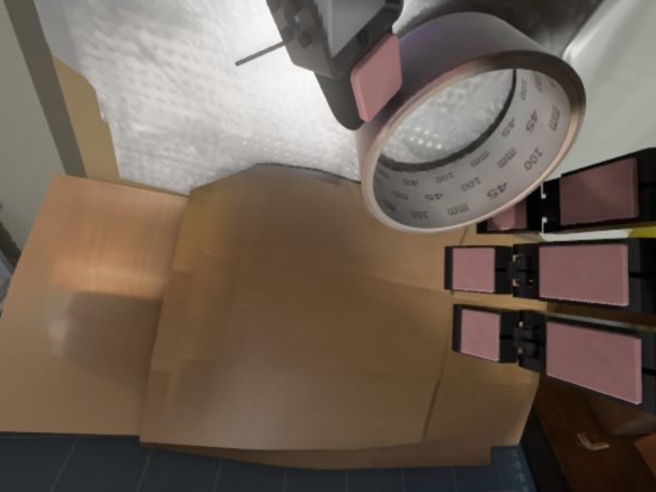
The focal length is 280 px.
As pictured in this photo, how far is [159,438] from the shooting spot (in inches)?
6.89

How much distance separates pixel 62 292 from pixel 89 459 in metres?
0.111

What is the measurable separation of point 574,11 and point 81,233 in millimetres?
299

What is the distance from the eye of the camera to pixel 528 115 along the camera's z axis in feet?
0.460

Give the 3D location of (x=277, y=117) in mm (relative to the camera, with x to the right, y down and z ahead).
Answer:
(-29, -75, 165)

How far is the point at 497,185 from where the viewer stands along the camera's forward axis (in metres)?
0.151

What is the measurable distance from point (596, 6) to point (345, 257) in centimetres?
17.6

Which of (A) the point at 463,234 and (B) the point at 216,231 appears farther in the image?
(A) the point at 463,234

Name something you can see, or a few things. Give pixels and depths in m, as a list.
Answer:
- tape roll (559,89): 0.107 m

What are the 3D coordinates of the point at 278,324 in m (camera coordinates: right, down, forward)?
(-0.032, 0.051, 0.182)

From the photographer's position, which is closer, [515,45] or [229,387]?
[515,45]

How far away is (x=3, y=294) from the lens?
1255 mm

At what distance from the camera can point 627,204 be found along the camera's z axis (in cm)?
10.9

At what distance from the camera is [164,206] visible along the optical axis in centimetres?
20.3

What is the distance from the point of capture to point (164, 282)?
0.620ft

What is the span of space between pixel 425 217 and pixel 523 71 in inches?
3.23

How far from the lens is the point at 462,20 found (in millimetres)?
119

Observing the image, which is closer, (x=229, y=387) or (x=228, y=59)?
(x=228, y=59)
